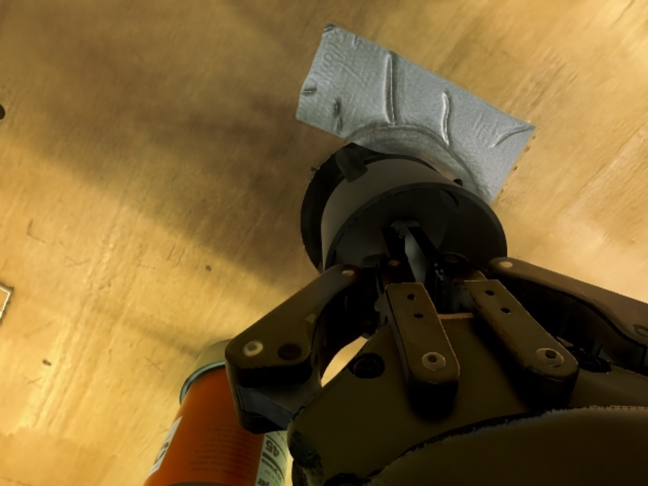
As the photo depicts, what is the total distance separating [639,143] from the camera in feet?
0.597

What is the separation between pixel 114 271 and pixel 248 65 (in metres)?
0.151

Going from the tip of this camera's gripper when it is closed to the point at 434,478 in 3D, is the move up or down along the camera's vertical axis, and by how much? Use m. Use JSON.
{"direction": "down", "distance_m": 0.025}

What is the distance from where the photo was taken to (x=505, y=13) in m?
0.159

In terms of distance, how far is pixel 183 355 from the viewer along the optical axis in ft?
0.791

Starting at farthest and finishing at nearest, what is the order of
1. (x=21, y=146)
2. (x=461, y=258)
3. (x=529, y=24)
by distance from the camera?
1. (x=21, y=146)
2. (x=529, y=24)
3. (x=461, y=258)

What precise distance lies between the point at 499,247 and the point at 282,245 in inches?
4.82

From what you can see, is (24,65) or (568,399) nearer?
(568,399)

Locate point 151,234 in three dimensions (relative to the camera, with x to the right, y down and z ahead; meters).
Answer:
(-0.104, -0.005, 0.205)

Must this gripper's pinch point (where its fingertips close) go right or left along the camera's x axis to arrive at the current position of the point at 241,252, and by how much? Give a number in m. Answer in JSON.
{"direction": "left", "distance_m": 0.091}

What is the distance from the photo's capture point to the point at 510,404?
6.9 centimetres

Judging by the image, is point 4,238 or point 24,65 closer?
point 24,65

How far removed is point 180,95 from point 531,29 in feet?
0.596

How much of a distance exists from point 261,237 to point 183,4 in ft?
0.402

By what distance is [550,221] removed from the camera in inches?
7.89

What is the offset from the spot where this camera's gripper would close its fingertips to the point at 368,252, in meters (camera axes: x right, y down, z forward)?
(-0.012, 0.004, 0.034)

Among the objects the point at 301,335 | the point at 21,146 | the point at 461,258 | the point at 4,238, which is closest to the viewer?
the point at 301,335

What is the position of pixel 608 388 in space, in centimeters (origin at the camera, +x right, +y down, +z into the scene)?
(6.3, 3.2, 7.0)

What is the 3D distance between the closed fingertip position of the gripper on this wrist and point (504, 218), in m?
0.080

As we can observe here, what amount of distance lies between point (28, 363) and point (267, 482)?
20.2 cm

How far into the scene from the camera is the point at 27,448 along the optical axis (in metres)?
0.277

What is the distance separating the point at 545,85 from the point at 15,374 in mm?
391

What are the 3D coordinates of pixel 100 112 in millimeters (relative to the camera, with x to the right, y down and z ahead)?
(-117, -69, 179)

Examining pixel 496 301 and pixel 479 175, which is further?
pixel 479 175

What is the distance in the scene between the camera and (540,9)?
158 mm

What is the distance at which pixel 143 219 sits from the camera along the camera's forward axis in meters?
0.202

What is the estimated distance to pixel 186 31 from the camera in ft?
0.539
